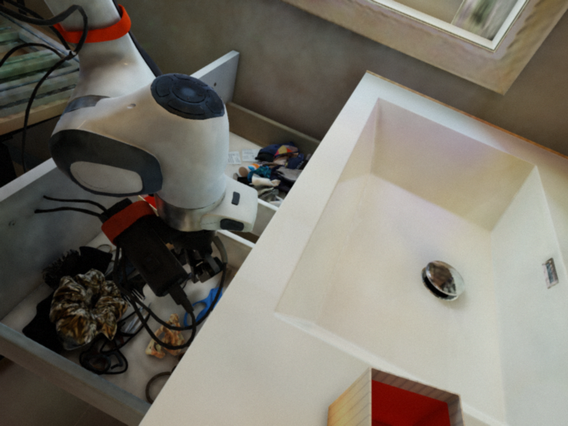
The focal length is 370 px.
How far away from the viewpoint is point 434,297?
580 millimetres

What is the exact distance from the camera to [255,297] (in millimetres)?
343

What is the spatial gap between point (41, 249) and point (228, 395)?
411 millimetres

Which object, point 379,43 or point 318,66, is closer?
point 379,43

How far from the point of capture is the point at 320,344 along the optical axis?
32.7cm

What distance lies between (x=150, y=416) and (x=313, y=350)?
0.450ft

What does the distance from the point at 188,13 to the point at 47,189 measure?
0.600 meters

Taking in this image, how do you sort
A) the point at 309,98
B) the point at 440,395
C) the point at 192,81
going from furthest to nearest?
the point at 309,98 > the point at 192,81 > the point at 440,395

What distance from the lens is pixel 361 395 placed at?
0.233 meters

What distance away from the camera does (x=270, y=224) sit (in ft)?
1.356

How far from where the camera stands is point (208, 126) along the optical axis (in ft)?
1.160

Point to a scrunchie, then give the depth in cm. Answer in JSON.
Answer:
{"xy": [68, 318], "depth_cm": 48.0}

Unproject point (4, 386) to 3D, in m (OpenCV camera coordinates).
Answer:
(-0.748, 0.465, 0.985)

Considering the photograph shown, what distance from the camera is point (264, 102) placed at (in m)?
0.952

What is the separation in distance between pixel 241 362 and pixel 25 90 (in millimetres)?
644

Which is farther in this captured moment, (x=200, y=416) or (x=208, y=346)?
(x=208, y=346)

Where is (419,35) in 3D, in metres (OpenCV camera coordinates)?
(0.268, -0.351, 0.729)

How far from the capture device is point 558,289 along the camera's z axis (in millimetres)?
491
